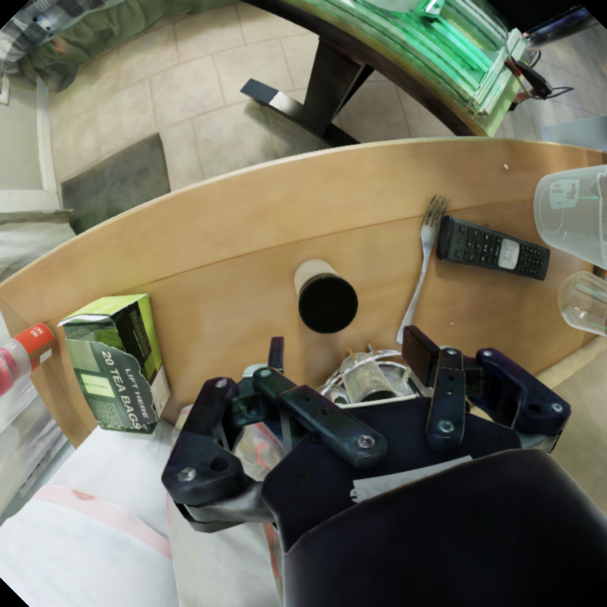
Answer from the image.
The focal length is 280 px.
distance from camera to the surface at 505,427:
7.0 centimeters
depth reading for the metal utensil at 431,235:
28.5 centimeters
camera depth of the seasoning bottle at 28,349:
22.8 centimeters
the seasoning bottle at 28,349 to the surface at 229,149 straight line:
104.2 centimeters
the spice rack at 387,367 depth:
32.6 centimeters
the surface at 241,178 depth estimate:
25.6 centimeters
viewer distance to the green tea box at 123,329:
22.1 centimeters
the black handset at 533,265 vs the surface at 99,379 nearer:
the surface at 99,379
